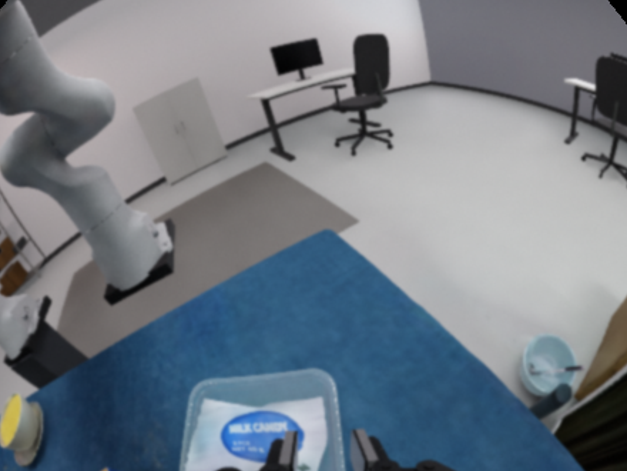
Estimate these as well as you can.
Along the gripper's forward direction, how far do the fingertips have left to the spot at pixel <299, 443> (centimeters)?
8.0 centimeters or so.

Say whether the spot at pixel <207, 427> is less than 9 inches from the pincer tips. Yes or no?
Yes

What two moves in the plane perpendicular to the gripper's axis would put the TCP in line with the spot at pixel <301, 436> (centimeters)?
To center the spot at pixel <301, 436> on the tool axis, the gripper moves 1.5 centimeters to the left and 4.0 centimeters down.

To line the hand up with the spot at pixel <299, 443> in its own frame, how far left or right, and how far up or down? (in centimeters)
Move 1.6 centimeters to the left and 4.5 centimeters down.

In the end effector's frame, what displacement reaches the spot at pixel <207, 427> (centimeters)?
In the end effector's own frame, reaching the spot at pixel <207, 427> takes a move of 10.6 centimeters to the left, 4.3 centimeters down and 9.4 centimeters forward.

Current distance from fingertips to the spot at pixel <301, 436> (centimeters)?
My estimate: 9.5 centimeters.

